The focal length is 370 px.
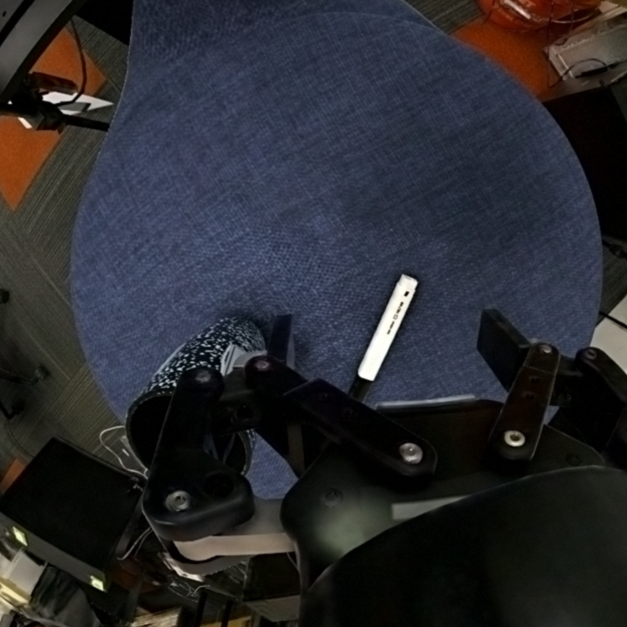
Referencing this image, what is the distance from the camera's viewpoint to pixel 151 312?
35.7cm

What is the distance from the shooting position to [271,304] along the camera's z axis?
0.350 meters

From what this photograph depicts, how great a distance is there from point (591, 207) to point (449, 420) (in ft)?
1.177

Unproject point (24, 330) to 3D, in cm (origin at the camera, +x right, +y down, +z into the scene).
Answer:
(-119.1, 8.3, 121.5)

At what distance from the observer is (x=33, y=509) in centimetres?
102.2

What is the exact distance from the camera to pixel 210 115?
0.950 ft

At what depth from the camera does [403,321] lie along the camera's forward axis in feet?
1.159

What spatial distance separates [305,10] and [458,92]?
0.157m

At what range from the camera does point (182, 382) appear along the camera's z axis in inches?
4.25

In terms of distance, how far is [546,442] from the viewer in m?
0.079

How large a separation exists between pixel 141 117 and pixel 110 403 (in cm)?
32.2

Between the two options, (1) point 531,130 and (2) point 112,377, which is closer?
(1) point 531,130

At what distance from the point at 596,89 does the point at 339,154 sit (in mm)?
674

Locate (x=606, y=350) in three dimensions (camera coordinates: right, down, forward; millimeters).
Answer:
(1007, 141, 1001)

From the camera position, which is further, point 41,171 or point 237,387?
point 41,171

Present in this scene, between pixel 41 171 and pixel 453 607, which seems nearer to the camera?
pixel 453 607

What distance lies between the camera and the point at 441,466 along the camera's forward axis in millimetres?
77
